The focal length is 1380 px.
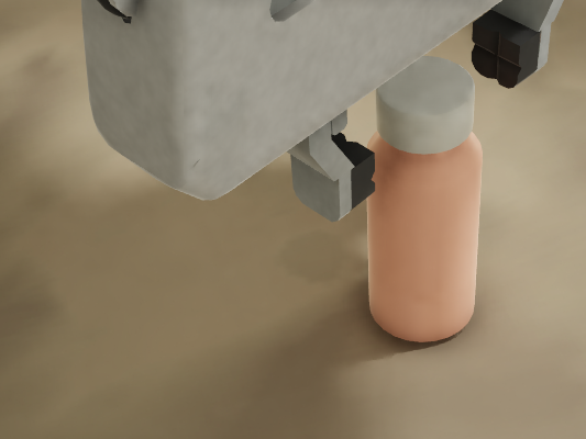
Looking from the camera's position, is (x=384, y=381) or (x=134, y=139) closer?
(x=134, y=139)

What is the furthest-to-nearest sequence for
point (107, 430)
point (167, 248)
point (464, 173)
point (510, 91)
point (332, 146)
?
point (510, 91) > point (167, 248) > point (107, 430) > point (464, 173) > point (332, 146)

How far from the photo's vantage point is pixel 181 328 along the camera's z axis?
0.449m

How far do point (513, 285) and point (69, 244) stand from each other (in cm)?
15.3

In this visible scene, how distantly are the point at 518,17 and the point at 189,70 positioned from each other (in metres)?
0.152

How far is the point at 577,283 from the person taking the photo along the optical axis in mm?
454

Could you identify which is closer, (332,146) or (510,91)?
(332,146)

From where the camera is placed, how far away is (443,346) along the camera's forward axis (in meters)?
0.437

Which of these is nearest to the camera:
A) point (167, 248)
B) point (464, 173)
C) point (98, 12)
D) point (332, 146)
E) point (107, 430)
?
point (98, 12)

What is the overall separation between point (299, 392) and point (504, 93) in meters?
0.162

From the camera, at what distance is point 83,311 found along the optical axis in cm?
45.7

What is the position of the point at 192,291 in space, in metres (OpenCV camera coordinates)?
(-0.033, 0.024, 0.460)

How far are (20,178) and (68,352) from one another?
9.0 centimetres

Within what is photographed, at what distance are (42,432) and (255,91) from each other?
0.541 feet

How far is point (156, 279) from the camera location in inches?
18.32

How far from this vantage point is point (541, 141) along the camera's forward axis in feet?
1.659

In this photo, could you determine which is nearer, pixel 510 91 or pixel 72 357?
pixel 72 357

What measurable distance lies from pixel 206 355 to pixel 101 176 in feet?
0.320

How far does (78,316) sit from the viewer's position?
1.492 feet

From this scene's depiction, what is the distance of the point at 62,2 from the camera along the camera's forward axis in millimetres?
587

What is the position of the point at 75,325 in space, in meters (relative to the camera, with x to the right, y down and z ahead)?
(-0.071, 0.035, 0.452)

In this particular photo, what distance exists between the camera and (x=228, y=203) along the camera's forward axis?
1.609 feet

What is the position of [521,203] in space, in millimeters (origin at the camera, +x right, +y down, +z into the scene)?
(80, -6, 482)
